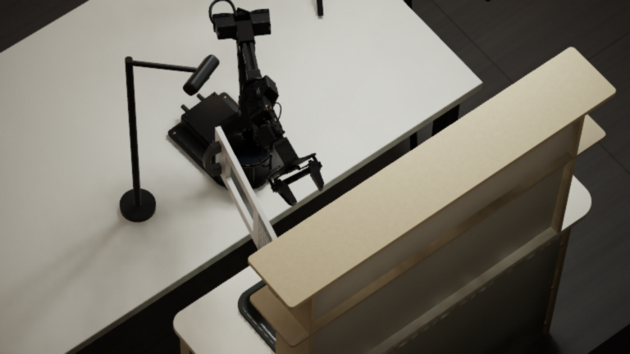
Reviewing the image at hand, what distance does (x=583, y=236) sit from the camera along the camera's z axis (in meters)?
5.44

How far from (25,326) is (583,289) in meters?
1.25

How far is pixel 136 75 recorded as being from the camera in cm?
509.8

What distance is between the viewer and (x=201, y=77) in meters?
4.53

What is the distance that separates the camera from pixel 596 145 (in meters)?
5.56

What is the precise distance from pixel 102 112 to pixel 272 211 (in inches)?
15.91

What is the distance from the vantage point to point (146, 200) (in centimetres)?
492.9

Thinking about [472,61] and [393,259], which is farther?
[472,61]

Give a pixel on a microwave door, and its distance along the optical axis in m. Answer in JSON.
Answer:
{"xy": [251, 212], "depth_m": 4.441}

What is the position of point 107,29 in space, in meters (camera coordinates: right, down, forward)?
(-0.417, -0.298, 5.157)

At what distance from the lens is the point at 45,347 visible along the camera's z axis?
4764mm

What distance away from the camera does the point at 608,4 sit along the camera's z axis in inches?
227.03

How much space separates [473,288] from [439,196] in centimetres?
41.3

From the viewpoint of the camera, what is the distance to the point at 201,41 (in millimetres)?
5147

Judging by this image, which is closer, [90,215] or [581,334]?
[90,215]

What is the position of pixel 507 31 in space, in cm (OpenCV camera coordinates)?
(42.9, -32.5, 571.9)

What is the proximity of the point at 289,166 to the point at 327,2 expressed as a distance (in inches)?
31.08
